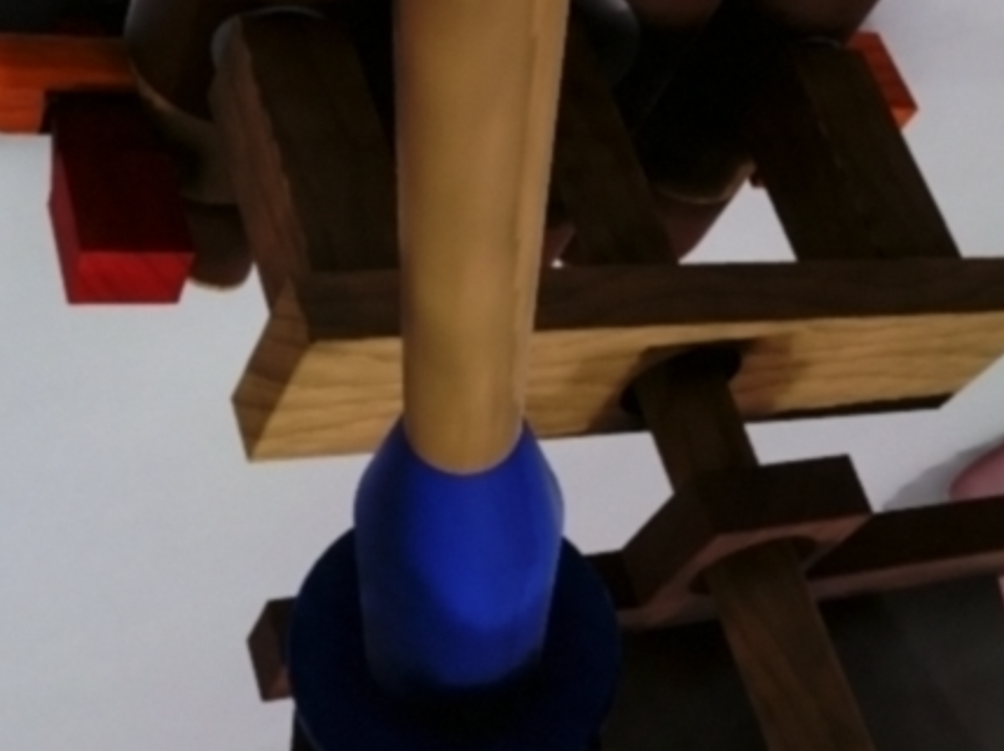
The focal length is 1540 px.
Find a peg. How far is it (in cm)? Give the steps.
Pixel: (22, 73)
Edge pixels: (8, 33), (8, 135)
Size in pixels = 135 - 33 = 102 px
True size ≈ 1.4 cm
Distance = focal length * true size / size in pixels = 1540 * 1.4 / 102 = 21.1 cm
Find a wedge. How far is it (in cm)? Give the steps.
Pixel: (120, 216)
Edge pixels: (49, 197), (182, 197)
Size in pixels = 182 - 49 = 133 px
True size ≈ 1.9 cm
Distance = focal length * true size / size in pixels = 1540 * 1.9 / 133 = 22.0 cm
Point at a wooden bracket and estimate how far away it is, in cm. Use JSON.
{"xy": [869, 324], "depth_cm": 21.1}
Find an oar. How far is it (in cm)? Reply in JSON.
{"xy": [413, 700], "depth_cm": 10.0}
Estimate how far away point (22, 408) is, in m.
0.319
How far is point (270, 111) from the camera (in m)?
0.196
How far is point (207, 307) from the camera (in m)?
0.307
